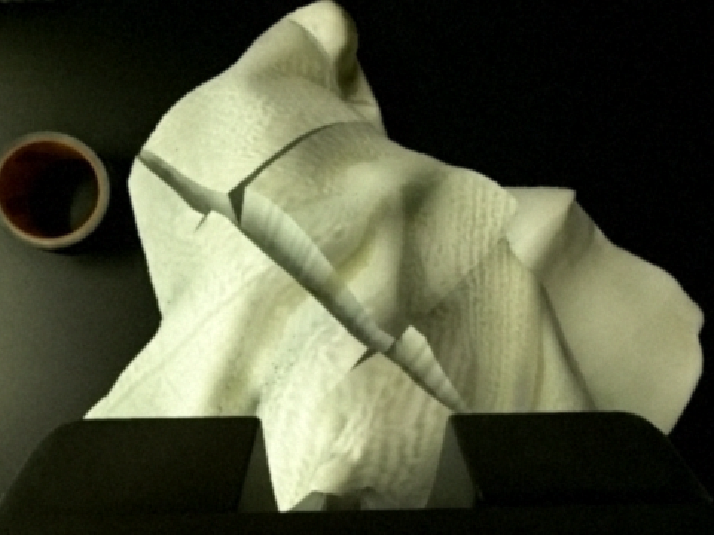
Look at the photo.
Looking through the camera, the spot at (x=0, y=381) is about 23cm away.
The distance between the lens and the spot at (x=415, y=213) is 18cm.
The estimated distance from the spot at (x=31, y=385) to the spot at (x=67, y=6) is 17cm.
